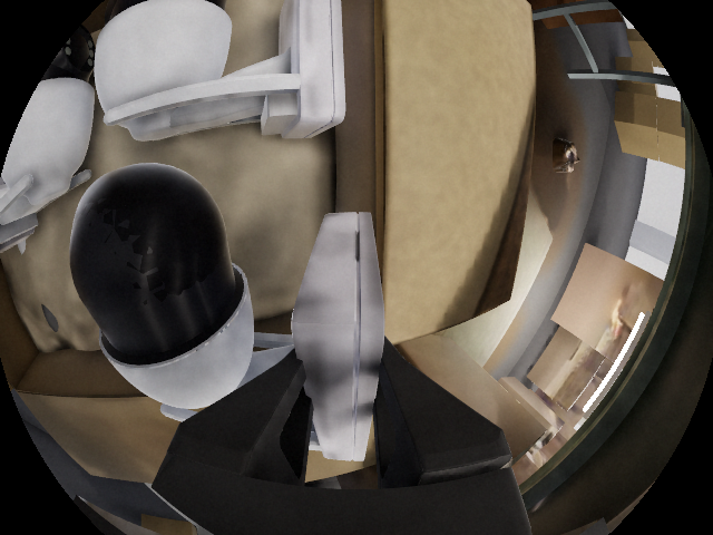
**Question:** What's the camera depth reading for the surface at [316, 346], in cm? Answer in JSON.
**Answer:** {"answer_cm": 7.3}

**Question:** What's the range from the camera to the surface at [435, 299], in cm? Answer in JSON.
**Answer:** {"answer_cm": 23.0}

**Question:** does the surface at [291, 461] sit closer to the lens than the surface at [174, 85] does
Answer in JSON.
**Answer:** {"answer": true}

